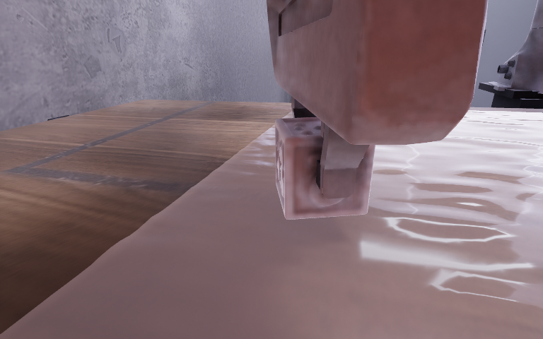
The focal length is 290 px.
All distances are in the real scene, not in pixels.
Distance (the point at (395, 128), the point at (166, 66)) = 37.7 inches
point-to-point distance the point at (170, 126)–the point at (70, 97) = 11.5 inches
the point at (145, 151) depth (from camera) = 14.4 inches
farther item, the point at (298, 192) vs the point at (114, 97) = The point at (114, 97)
the point at (395, 128) distance from lens = 3.3 inches
depth gap the point at (166, 66) vs the point at (70, 97) = 11.6 inches
